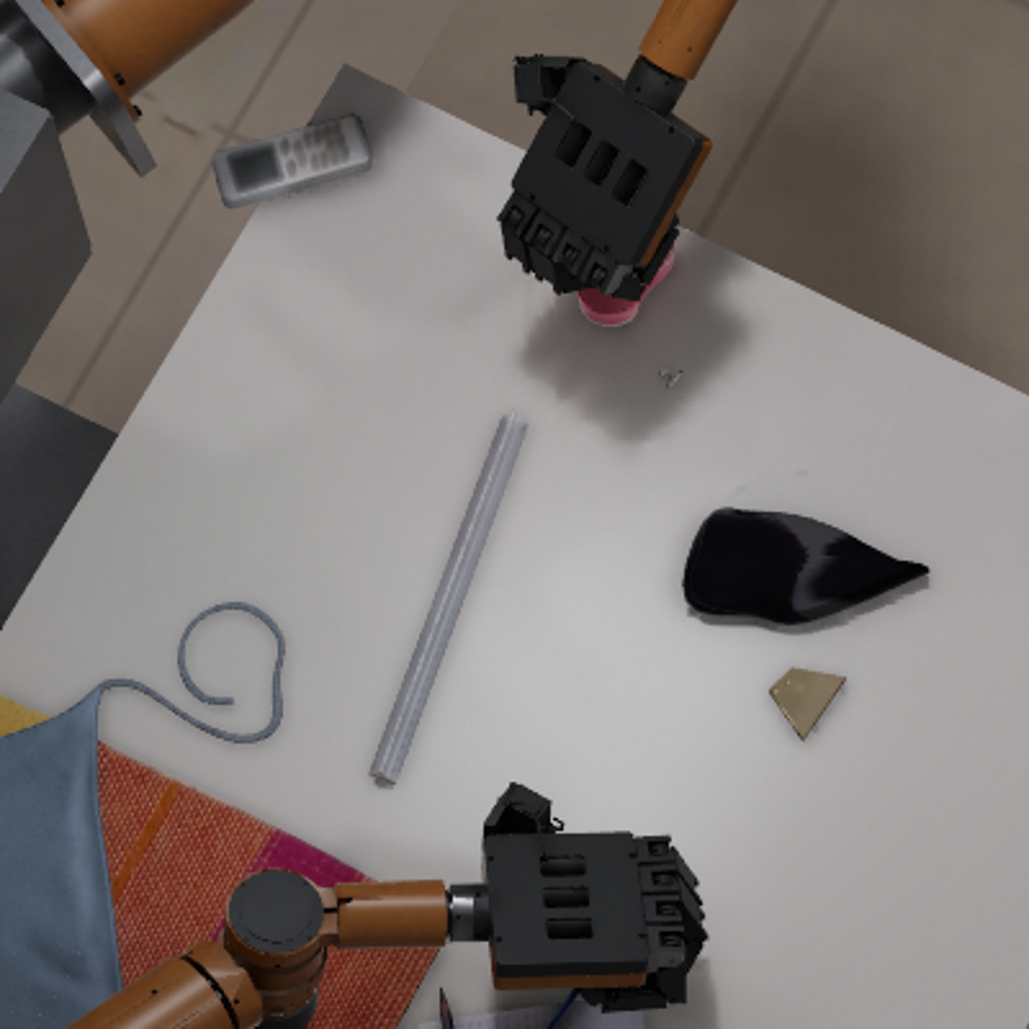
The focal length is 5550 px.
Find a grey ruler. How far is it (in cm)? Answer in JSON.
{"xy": [497, 456], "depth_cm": 456.2}
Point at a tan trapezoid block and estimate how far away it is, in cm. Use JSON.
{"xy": [806, 706], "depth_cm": 449.7}
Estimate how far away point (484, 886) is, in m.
4.259
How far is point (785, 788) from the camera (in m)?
4.483
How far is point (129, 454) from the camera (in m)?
4.586
